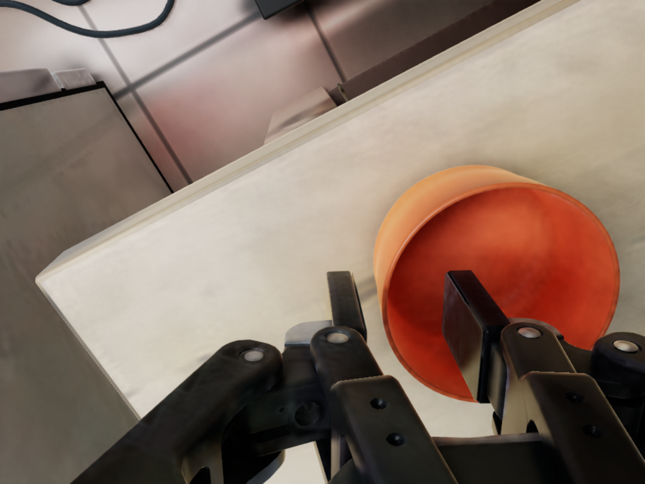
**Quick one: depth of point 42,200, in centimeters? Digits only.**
65

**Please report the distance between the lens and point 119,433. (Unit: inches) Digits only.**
23

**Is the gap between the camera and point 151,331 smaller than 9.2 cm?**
no

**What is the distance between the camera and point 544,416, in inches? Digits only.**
4

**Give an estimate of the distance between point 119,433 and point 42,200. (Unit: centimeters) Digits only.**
28

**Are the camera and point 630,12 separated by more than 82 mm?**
yes

